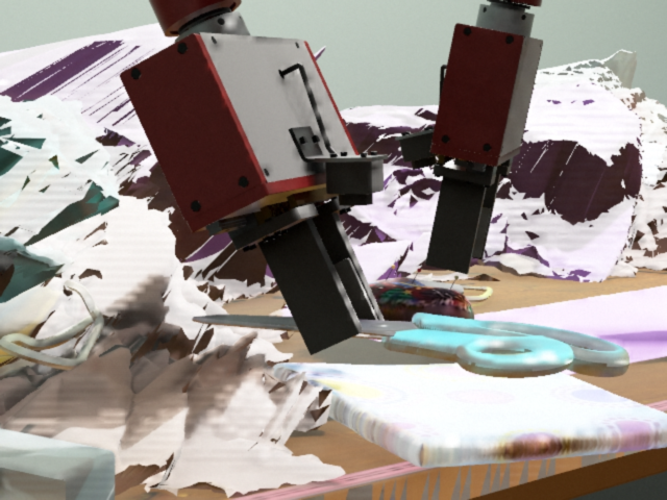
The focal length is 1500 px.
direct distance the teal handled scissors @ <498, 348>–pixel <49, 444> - 266mm
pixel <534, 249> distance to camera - 1299mm
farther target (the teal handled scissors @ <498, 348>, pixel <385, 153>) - pixel <385, 153>
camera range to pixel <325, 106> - 811mm
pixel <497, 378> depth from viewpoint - 784mm
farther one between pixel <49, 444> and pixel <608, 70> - pixel <608, 70>
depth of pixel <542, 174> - 1342mm
